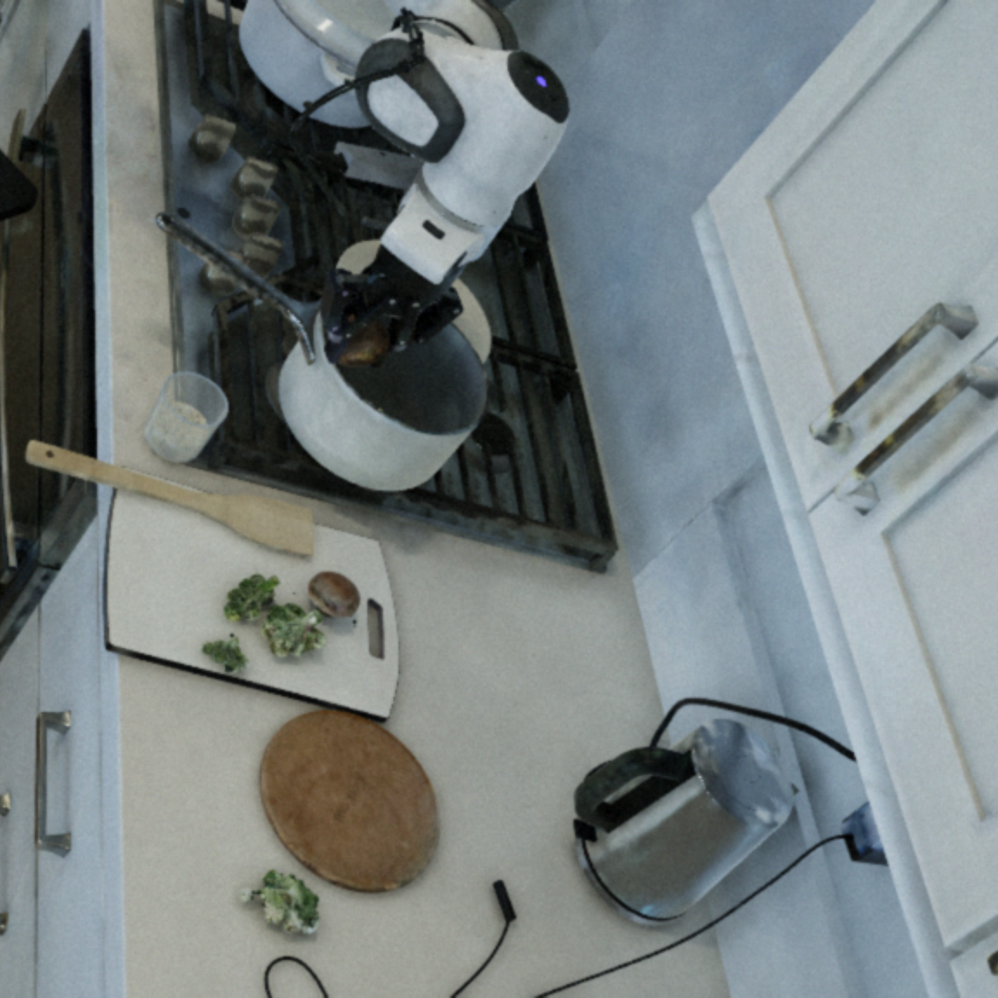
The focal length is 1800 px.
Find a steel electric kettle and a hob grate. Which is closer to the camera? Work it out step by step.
Steel electric kettle: at (628, 811), depth ≈ 170.9 cm
Hob grate: at (558, 373), depth ≈ 216.0 cm
Depths: 170.9 < 216.0
Closer to the camera: steel electric kettle
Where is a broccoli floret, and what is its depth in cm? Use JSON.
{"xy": [293, 919], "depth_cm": 152.3}
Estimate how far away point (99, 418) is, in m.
1.822
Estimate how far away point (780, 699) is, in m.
1.834
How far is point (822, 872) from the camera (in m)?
1.709
